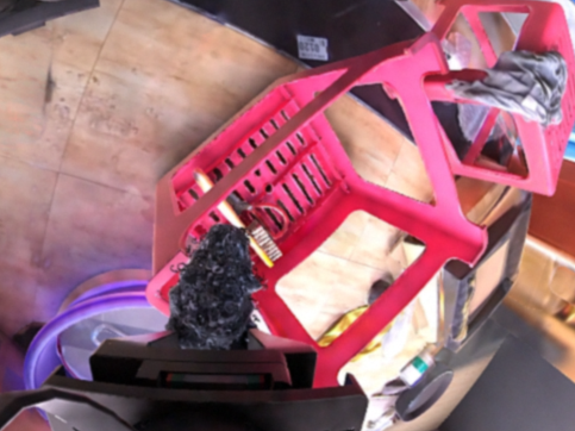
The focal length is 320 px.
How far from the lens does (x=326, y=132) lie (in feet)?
1.793

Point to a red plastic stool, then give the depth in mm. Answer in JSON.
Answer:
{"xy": [424, 225], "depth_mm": 491}

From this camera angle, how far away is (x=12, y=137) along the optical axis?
1.113ft

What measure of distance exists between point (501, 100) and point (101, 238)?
65.6cm

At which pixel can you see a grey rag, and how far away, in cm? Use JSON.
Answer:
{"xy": [544, 73], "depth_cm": 35.4}

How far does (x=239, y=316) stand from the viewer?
5.96 inches

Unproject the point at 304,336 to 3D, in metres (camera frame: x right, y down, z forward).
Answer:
(0.029, 0.180, 0.466)

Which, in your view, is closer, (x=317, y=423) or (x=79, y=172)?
(x=317, y=423)

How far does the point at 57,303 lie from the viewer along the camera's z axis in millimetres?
447

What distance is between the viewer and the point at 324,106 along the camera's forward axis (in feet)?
0.857

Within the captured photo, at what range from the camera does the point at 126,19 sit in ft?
1.209

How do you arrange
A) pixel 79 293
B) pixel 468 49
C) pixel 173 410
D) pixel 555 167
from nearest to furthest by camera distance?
pixel 173 410
pixel 79 293
pixel 555 167
pixel 468 49

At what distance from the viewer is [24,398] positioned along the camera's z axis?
23 mm

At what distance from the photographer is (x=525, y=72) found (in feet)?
1.196

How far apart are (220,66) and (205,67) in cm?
2.5

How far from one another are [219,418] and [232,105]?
47.8cm

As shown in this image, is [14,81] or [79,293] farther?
[79,293]

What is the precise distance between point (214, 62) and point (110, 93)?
165mm

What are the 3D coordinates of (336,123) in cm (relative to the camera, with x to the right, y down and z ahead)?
(9.4, -17.1, 58.7)
